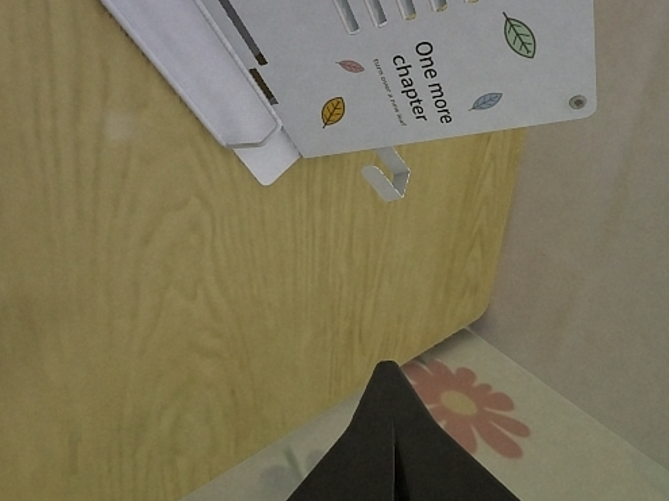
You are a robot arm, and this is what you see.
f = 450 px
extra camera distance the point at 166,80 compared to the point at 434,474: 0.185 m
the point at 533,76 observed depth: 0.215 m
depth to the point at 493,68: 0.218 m
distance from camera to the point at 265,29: 0.239 m
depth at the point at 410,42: 0.220 m
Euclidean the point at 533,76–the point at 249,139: 0.173 m
